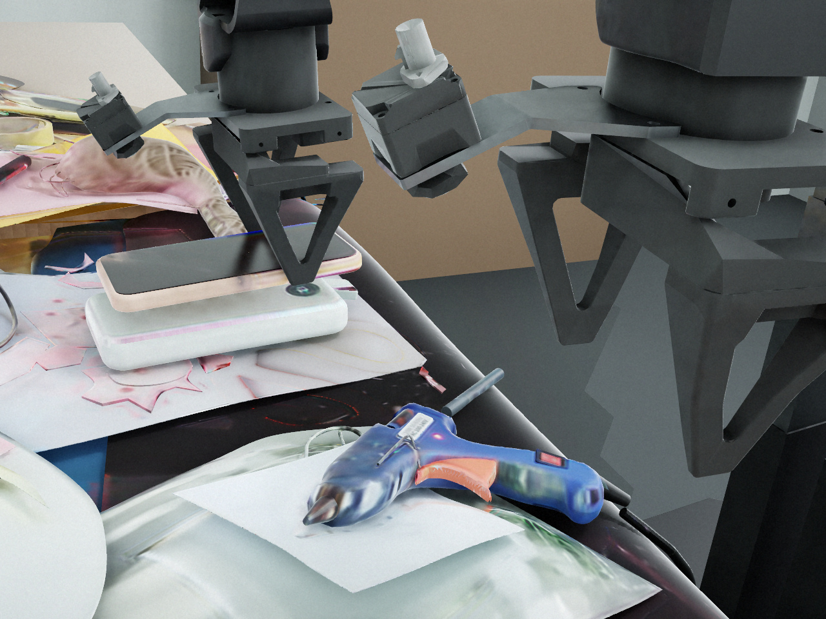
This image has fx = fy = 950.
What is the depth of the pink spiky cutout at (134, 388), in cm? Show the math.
True span ≈ 5.8 cm
Opposite edges: (84, 393), (192, 384)
Span in pixels = √((192 − 84)² + (393 − 384)²) = 108 px
Distance from the camera = focal length × true span ÷ span in pixels = 950 × 5.8 ÷ 108 = 51.0 cm
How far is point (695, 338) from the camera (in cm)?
24.7
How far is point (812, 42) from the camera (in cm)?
24.3
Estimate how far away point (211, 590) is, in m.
0.362
